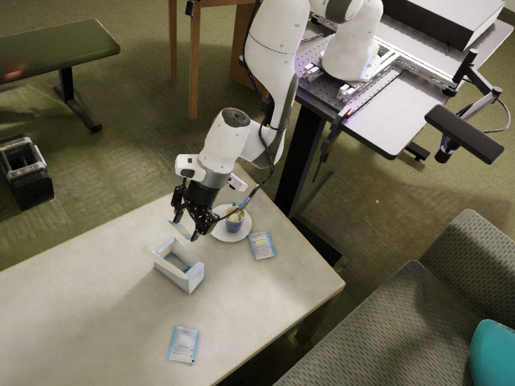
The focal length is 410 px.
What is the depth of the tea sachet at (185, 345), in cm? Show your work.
Actual size ≈ 6.8 cm
Edge pixels: (170, 342), (196, 348)
Size in the image = √((196 - 170)² + (348 - 342)²) = 27 px
Distance from the camera = focal length × actual size / size in the image = 410 × 6.8 / 27 = 103.3 cm
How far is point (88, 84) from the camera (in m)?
2.347
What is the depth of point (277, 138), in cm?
96.9
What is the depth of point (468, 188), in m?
2.203
